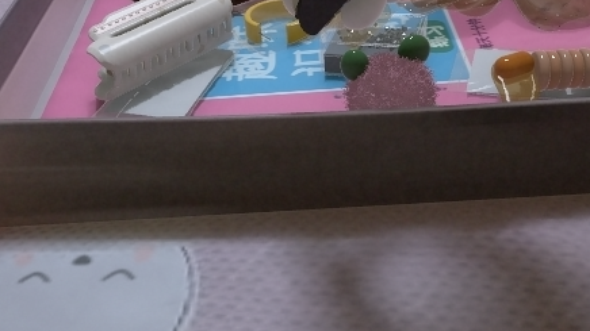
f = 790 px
Looking at this photo, what's the depth of the pink pompom hair clip near 378,83?
316 mm
Looking at this photo, what's the depth of pixel 351,193?
305 mm
Looking at this photo, what's the depth of pixel 551,129?
286 mm
Looking at this photo, what's the depth of pixel 10,11?
366 mm
Looking at this photo, what's the depth of pixel 91,24?
446 mm
Looking at this photo, what's the depth of pixel 514,141?
289 mm
What's the camera depth reading for pixel 356,84?
324 mm
